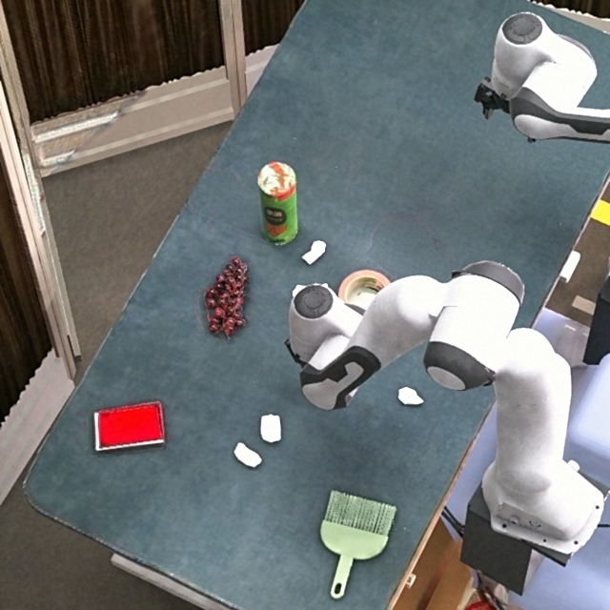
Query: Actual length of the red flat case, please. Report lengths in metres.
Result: Around 0.13 m.
